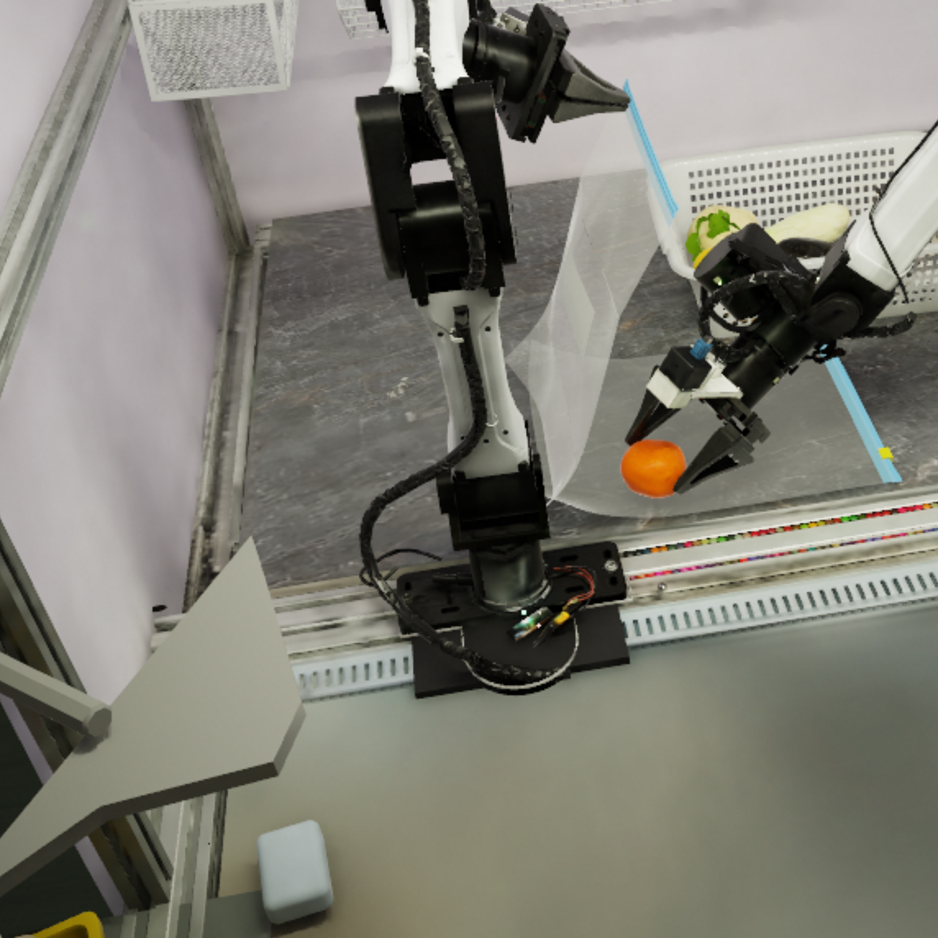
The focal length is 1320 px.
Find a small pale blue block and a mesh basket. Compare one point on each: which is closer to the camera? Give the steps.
Small pale blue block: pixel (284, 878), depth ≈ 92.5 cm
Mesh basket: pixel (287, 27), depth ≈ 141.0 cm
Comparison: 92.5 < 141.0
Closer: small pale blue block
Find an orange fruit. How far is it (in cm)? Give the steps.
Position in the image: (640, 461)
Opposite edges: (639, 494), (664, 441)
Span in the image = √((664 − 639)² + (494 − 441)²) = 59 px
Actual span ≈ 5.5 cm
Distance from the camera = focal length × actual span / span in the image = 1320 × 5.5 / 59 = 123.1 cm
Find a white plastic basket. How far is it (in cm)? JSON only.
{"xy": [684, 164], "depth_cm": 154.4}
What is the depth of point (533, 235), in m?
1.652
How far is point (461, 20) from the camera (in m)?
0.988
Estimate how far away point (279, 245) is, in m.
1.678
